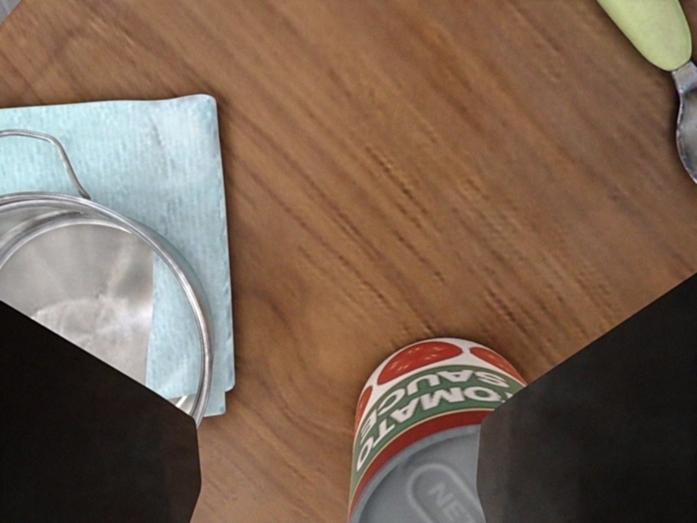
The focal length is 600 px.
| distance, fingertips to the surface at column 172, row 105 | 5.9 inches |
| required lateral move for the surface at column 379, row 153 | right |
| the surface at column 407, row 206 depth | 8.4 inches |
